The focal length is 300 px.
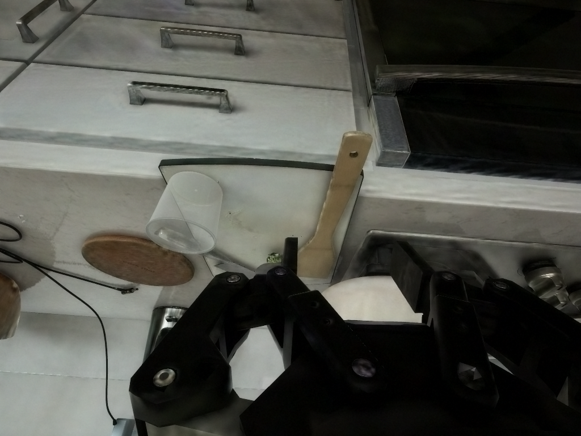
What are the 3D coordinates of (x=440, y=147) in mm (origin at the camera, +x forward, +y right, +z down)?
(410, 208, -98)

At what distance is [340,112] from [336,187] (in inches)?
7.92

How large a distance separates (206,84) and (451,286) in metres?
0.475

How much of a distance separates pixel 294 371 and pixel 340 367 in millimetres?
14

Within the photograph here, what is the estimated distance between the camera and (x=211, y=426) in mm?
71

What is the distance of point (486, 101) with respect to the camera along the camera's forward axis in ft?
1.580

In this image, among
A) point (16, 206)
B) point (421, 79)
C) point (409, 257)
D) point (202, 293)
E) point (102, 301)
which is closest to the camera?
point (202, 293)

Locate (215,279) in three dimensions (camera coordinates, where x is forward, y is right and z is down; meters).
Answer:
(0.116, -0.029, 0.024)

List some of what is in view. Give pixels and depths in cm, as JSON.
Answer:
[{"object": "translucent cup", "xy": [190, 210], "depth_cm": 28.0}, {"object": "wooden spatula", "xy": [318, 257], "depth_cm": 44.1}, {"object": "black cord", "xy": [128, 290], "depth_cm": 62.9}, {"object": "round trivet", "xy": [164, 271], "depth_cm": 52.9}, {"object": "drawer", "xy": [121, 105], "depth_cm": 43.1}]

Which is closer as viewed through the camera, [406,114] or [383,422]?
[383,422]

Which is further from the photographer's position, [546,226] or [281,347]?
[546,226]

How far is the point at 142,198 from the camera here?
0.371m

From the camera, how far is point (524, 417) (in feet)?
0.225

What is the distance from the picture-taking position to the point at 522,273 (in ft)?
1.502

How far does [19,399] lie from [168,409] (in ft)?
3.364

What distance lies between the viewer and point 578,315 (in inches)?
19.42

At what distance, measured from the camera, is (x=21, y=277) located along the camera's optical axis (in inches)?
24.46

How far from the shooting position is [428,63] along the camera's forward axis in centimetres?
54.0
